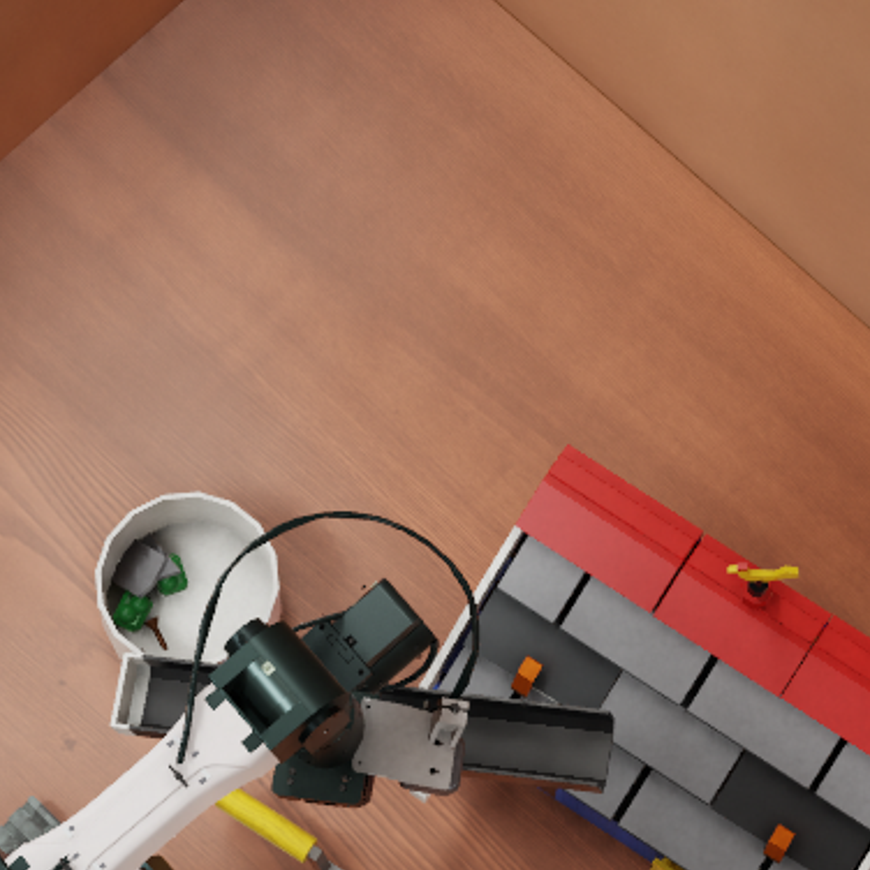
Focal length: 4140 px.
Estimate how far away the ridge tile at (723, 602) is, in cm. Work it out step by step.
Physical span ~ 11.1 cm
Edges: (678, 573), (805, 655)
Apparent span = sqrt((805 - 678)**2 + (655 - 573)**2) = 151 px
Depth = focal length * physical span / apparent span = 4140 * 11.1 / 151 = 304.3 cm
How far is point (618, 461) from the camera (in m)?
3.327
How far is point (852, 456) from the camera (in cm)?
333.6
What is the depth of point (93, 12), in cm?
332.6
